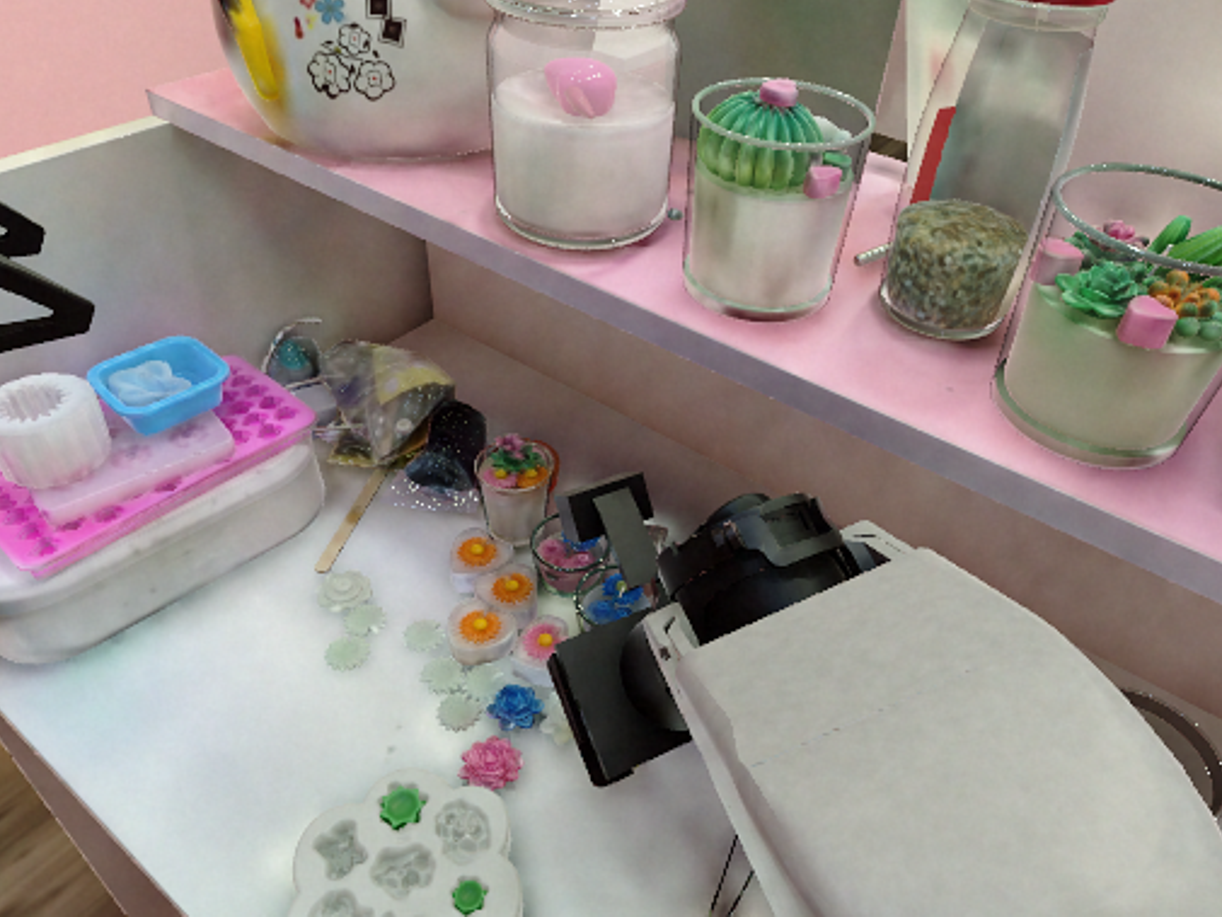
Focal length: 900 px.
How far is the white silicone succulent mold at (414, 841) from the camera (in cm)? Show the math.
Physical span ≈ 11.2 cm
Edges: (298, 841), (510, 841)
Apparent span = 510 − 298 = 212 px
Depth = focal length × physical span / apparent span = 900 × 11.2 / 212 = 47.5 cm
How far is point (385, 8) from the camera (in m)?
0.479
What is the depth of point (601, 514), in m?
0.442
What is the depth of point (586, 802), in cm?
52.9
